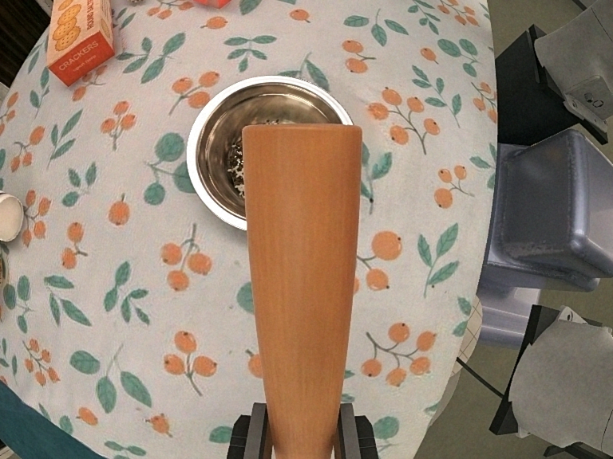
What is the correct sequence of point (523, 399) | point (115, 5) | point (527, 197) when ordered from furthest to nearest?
point (527, 197)
point (115, 5)
point (523, 399)

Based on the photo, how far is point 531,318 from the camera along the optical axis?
26.3 centimetres

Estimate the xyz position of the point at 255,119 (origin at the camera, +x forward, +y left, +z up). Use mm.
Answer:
(245, 47, 100)

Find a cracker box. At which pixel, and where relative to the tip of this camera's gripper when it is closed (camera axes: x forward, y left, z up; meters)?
[66,58], offset (0.106, 0.272, 0.275)

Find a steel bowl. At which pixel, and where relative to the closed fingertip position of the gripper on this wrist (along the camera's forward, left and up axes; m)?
(243, 107), offset (0.131, 0.053, 0.184)

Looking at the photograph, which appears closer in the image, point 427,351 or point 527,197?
point 427,351

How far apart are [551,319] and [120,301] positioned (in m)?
0.486

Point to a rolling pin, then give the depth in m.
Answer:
(308, 334), 0.060 m

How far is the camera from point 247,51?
26.3 centimetres

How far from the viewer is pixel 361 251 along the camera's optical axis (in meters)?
0.253

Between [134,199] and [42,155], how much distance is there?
0.164 metres

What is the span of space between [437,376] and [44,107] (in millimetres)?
568

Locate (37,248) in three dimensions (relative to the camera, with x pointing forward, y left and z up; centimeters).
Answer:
(22.1, 30.2, -2.1)

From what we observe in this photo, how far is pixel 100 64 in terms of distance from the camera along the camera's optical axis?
0.807 feet

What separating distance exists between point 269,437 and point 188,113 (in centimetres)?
27.2

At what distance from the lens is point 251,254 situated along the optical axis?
6.1cm

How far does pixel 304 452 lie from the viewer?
3.24 inches

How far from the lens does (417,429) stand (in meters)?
0.239

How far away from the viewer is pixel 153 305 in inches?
9.11

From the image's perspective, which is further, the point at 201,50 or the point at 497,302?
the point at 497,302
